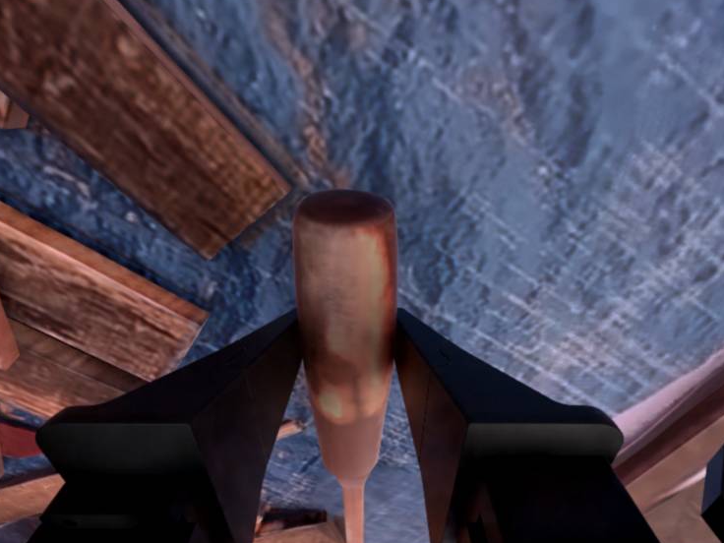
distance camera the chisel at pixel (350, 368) 107 mm
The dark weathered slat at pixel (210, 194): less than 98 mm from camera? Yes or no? no
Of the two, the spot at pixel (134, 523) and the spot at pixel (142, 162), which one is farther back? the spot at pixel (142, 162)
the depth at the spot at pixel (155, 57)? 110 mm
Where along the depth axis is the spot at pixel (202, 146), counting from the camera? 121 mm
